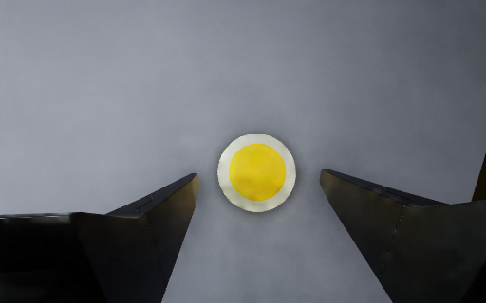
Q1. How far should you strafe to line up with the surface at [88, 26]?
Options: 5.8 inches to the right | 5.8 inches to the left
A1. 5.8 inches to the left

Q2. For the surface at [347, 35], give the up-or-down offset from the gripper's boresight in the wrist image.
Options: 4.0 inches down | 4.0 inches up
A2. 4.0 inches up

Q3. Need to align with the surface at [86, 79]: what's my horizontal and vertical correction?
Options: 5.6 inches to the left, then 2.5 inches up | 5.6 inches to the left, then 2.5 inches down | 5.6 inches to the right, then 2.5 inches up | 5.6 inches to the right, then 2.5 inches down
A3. 5.6 inches to the left, then 2.5 inches up

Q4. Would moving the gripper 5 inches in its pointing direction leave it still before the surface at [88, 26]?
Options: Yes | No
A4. No

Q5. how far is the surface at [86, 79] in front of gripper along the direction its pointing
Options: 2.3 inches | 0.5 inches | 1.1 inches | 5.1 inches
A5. 2.3 inches

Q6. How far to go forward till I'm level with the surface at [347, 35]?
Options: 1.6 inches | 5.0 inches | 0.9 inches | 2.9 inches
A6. 2.9 inches

